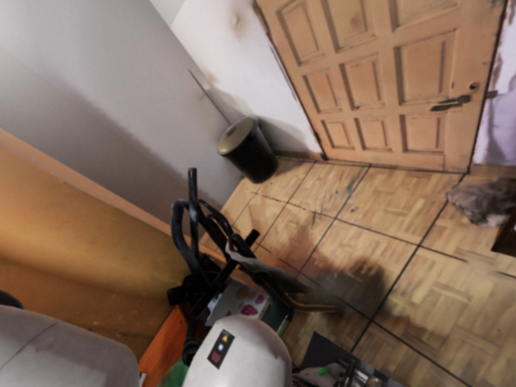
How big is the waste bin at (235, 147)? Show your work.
True size ≈ 62.6 cm
Opposite edges: (229, 127), (274, 173)
Size in the image = √((274 - 229)² + (173 - 127)²) = 64 px
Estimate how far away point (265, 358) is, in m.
0.18
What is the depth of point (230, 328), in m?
0.20
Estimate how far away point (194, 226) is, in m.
0.73
